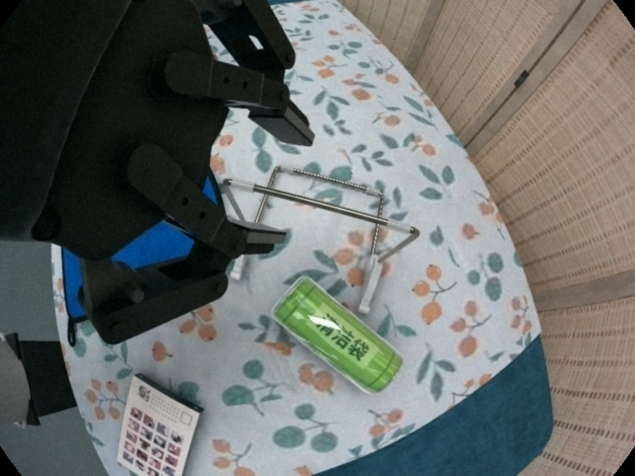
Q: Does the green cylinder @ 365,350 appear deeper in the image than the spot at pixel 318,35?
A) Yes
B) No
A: B)
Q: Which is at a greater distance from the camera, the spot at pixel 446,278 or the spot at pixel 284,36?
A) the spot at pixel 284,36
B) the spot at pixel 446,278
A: B)
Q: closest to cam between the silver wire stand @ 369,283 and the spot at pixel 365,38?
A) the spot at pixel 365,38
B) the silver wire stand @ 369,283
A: B)
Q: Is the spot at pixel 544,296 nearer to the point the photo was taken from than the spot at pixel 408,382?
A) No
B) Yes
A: A)
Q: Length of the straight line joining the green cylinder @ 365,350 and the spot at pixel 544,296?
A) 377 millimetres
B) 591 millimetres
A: B)
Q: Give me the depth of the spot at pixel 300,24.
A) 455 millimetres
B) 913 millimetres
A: A)
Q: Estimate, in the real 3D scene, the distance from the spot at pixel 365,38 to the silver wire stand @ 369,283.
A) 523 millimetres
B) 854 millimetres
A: A)
